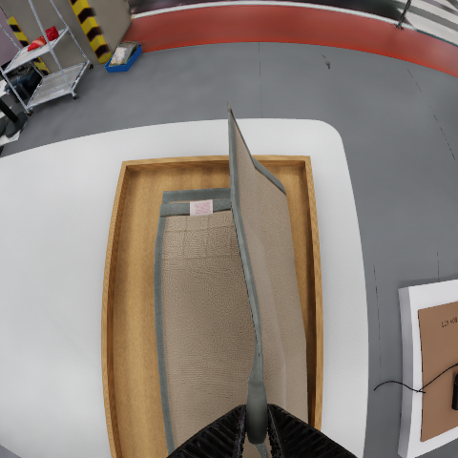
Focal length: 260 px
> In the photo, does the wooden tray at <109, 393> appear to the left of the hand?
Yes.
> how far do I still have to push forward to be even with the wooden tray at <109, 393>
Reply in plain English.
4.2 in.
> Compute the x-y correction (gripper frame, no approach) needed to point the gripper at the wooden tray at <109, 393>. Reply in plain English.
The gripper should go 6.8 in left and 5.5 in down.
